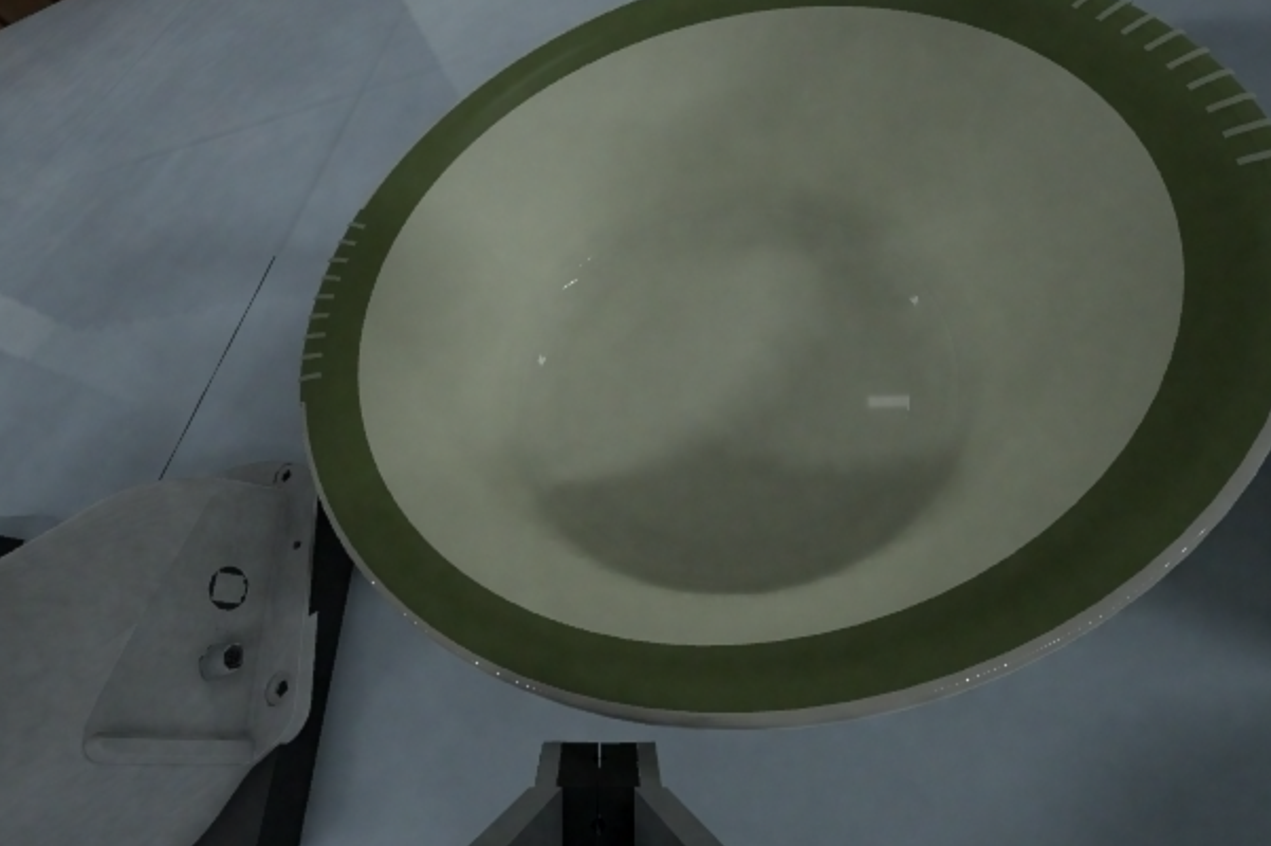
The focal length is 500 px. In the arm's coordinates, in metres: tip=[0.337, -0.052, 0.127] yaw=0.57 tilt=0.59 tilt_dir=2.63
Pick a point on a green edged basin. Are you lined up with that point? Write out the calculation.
Green edged basin: pixel (639, 256)
Spot straight below the gripper: (681, 724)
Offset right in the image: about -0.011 m
Offset up in the image: about 0.292 m
Image right, in the arm's axes = (cos(yaw), sin(yaw)) = (cos(0.57), sin(0.57)) = (0.842, 0.540)
Image up, in the arm's axes = (-sin(yaw), cos(yaw)) = (-0.540, 0.842)
Move = offset right * image right + offset up * image up = -0.011 * (0.842, 0.540) + 0.292 * (-0.540, 0.842) = (-0.167, 0.240) m
New position = tip + move = (0.337, -0.052) + (-0.167, 0.240) = (0.170, 0.188) m
Length of the move = sqrt((-0.167)^2 + 0.240^2) = 0.292 m
Lined up (within 0.02 m)? 0.292 >= 0.02, so no
